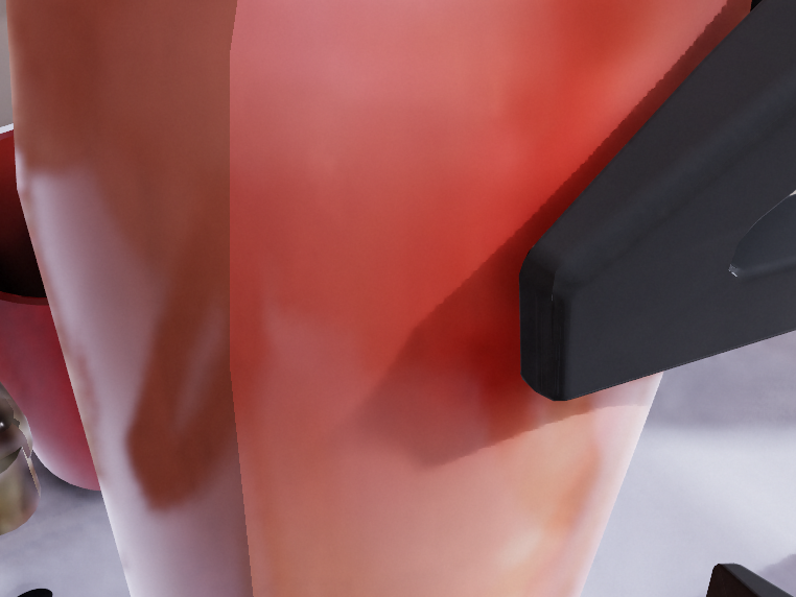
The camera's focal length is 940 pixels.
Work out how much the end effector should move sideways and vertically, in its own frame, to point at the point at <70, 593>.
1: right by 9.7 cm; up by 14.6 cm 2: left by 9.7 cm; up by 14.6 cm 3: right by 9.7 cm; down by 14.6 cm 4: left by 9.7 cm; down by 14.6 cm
4
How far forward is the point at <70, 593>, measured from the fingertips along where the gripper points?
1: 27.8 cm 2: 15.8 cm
2
